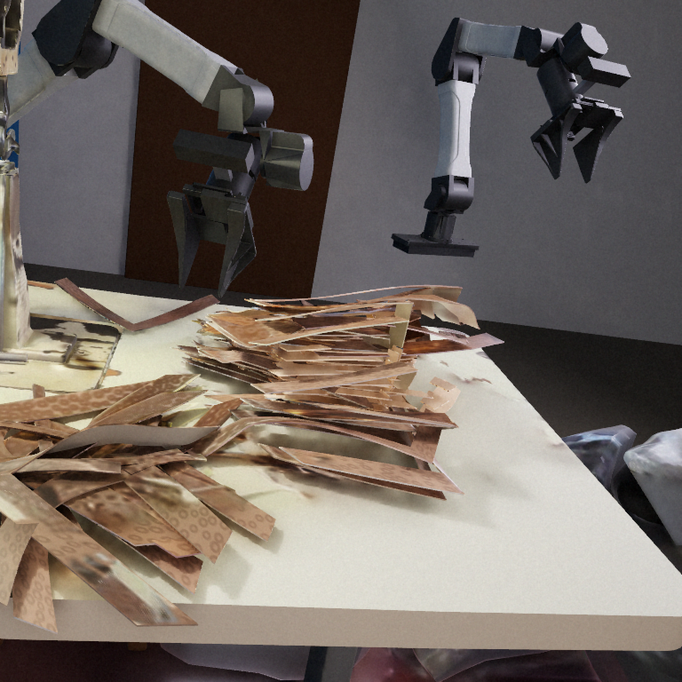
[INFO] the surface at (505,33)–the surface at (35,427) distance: 45.3in.
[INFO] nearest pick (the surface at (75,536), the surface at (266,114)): The surface at (75,536).
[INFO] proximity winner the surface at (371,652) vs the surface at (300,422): The surface at (300,422).
